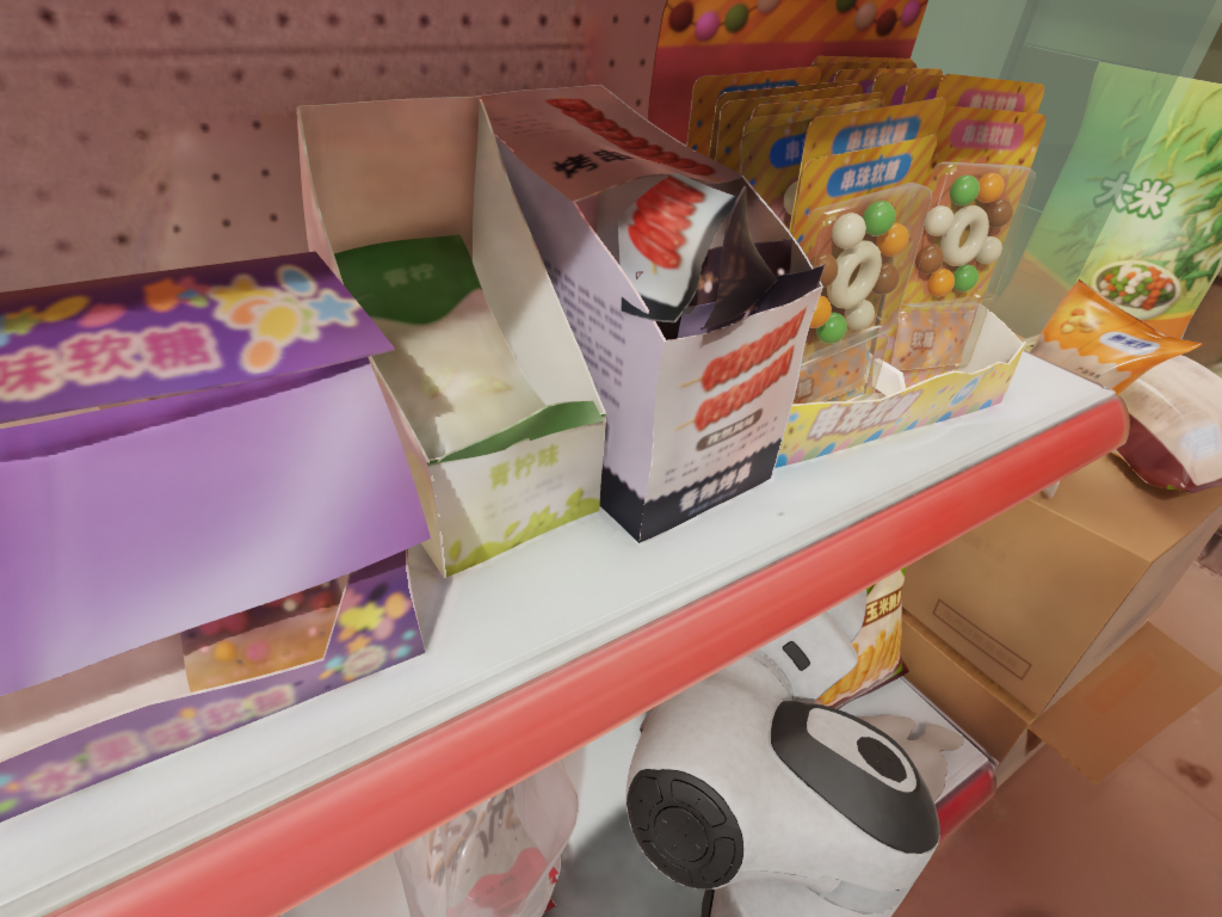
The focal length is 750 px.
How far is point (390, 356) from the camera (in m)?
0.361
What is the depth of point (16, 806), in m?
0.250
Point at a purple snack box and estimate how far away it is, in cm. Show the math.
Location: (325, 471)
Opposite edges: (163, 271), (222, 734)
Size in the image = √((222 − 163)² + (734 − 271)²) = 467 px
Physical size ≈ 16.9 cm
Depth = focal length × physical size ÷ size in the image = 750 × 16.9 ÷ 467 = 27.1 cm
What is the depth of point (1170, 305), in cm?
140.4
